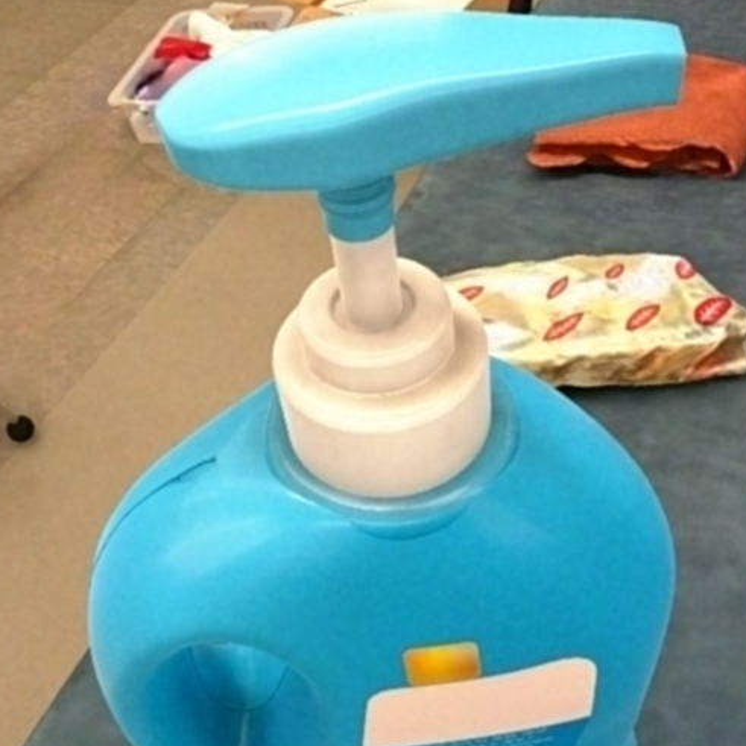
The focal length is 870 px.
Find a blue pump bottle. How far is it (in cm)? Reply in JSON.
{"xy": [435, 638], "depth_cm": 15.4}
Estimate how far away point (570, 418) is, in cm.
16.2
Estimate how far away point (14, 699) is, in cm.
117.3
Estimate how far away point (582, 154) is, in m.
0.536
